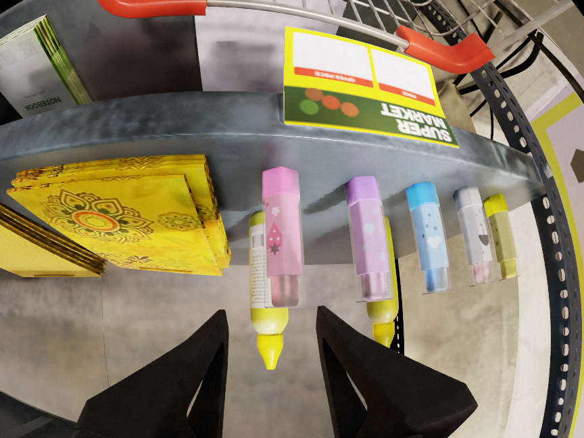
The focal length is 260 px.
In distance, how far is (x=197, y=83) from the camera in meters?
0.495

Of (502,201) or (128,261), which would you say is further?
(128,261)

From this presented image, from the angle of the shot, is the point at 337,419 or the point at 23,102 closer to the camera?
the point at 337,419

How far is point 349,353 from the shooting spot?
0.218 ft

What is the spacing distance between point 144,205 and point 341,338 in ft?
0.424

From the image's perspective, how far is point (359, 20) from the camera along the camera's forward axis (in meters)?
0.156

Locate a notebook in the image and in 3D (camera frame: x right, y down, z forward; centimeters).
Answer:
[26, 90], at (-57.8, -30.0, 29.8)

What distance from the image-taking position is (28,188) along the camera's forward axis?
3.89 inches

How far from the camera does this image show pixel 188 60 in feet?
1.412

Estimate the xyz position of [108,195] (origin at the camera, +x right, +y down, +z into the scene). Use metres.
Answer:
(-0.105, -0.015, 0.121)

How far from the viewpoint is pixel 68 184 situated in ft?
0.345

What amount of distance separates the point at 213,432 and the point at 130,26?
1.866 ft

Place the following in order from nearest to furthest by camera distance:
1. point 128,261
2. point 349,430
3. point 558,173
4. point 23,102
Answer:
point 349,430
point 128,261
point 23,102
point 558,173

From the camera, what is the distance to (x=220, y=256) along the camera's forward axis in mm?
255

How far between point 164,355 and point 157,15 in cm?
19.7

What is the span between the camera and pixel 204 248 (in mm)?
209

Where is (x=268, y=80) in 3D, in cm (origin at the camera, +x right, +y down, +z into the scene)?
(-4.2, -26.9, 45.0)

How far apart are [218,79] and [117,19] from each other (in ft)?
0.790
